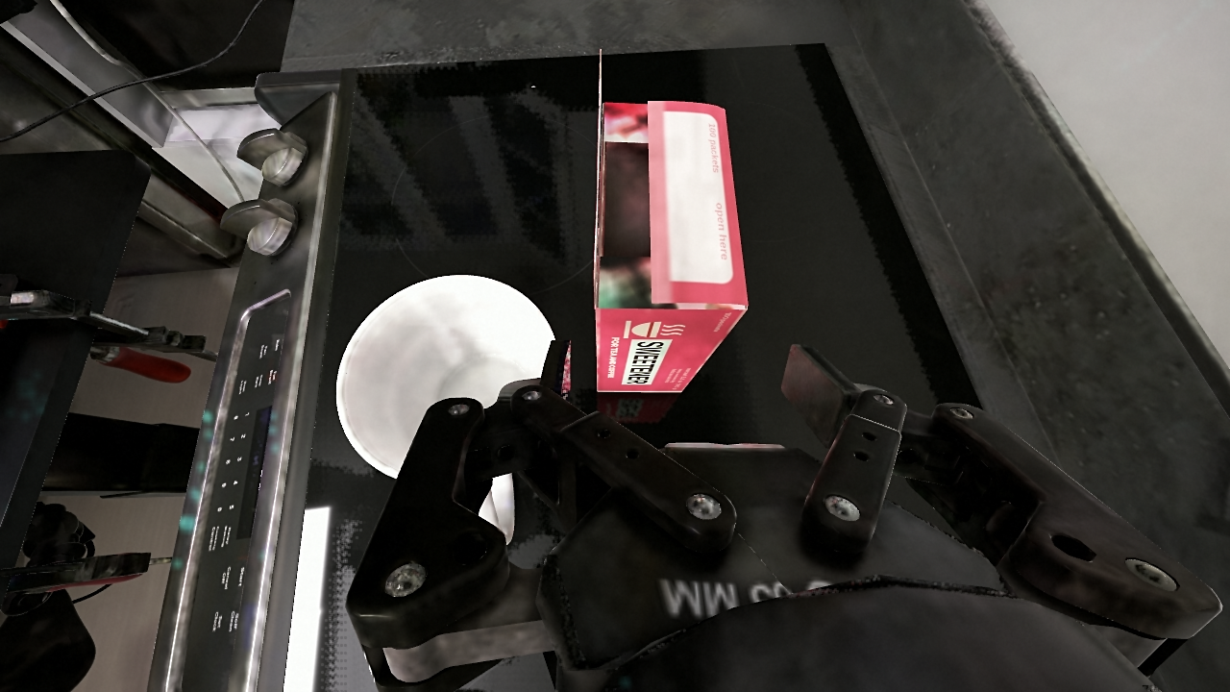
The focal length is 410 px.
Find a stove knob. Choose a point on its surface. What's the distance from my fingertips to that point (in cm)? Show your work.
Where the fingertips would meet: pixel (674, 350), depth ≈ 17.4 cm
Stove knob: pixel (274, 152), depth ≈ 38.5 cm
Forward = object depth − fingertip depth = 38.5 − 17.4 = 21.1 cm
Right of the fingertips ≈ -34.3 cm
Down from the fingertips ≈ -18.3 cm
Total distance = √(forward² + right² + down²) = √(21.1² + (-34.3)² + (-18.3)²) = 44.2 cm
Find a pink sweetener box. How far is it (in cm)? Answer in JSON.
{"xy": [669, 262], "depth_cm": 18.6}
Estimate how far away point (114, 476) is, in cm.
45.2
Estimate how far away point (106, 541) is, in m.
1.081
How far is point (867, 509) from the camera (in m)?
0.076
